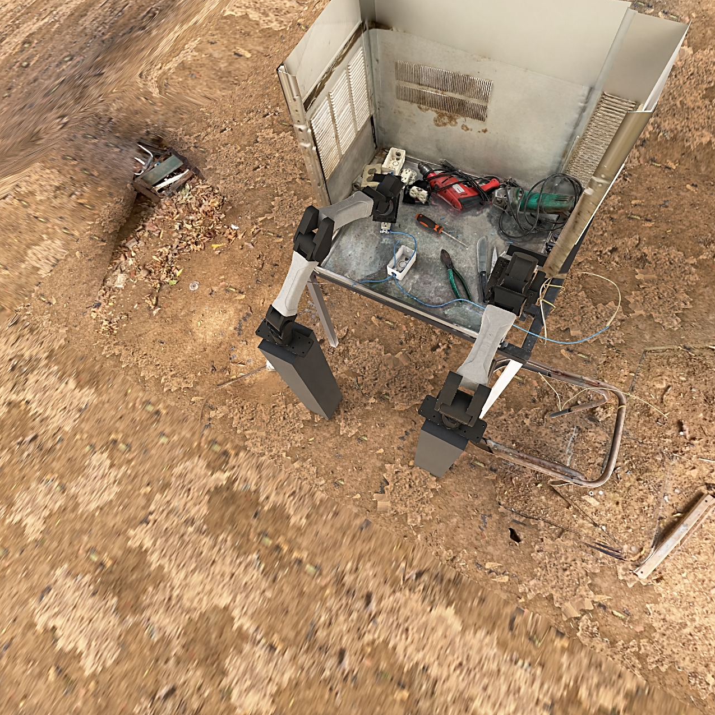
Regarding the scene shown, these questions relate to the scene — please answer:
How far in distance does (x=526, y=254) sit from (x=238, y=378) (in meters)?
1.737

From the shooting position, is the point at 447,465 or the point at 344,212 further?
the point at 447,465

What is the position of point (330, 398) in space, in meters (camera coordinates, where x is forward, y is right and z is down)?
(1.997, -0.130, 0.196)

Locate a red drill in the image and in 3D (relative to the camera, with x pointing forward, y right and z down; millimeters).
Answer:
[462,197], at (1526, 378, -578)

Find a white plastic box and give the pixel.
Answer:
[404, 257]

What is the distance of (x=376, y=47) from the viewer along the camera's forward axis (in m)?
1.358

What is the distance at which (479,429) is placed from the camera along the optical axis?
125.4cm

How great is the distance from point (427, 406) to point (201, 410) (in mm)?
1439

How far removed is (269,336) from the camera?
143.4cm

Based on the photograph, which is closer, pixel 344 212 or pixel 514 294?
pixel 514 294

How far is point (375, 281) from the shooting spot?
1.472 m

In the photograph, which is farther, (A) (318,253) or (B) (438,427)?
(B) (438,427)

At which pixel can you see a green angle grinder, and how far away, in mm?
(535, 202), 1450 mm

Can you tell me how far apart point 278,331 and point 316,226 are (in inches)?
14.11

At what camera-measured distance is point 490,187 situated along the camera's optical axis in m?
1.532

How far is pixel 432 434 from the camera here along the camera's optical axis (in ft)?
4.193

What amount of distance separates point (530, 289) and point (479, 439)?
1.492 feet

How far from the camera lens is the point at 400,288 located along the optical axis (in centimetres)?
146.1

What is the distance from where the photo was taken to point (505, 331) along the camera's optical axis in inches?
35.23

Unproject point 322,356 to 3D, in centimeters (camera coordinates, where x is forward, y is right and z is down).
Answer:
(164.5, -13.7, -0.2)
